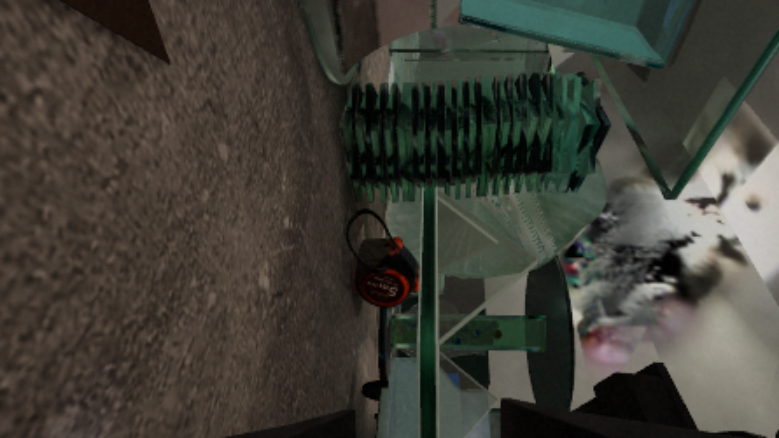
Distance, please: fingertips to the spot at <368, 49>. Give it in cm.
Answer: 30.1 centimetres.
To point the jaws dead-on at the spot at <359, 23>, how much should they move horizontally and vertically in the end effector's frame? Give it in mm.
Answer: Move the gripper 57 millimetres to the left and 206 millimetres up.
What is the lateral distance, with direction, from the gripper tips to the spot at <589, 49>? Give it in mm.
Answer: It comes to 129 millimetres to the right.
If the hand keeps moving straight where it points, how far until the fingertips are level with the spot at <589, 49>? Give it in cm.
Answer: The spot at <589, 49> is 23.1 centimetres ahead.
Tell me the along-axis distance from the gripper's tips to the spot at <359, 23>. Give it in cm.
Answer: Approx. 21.1 centimetres.
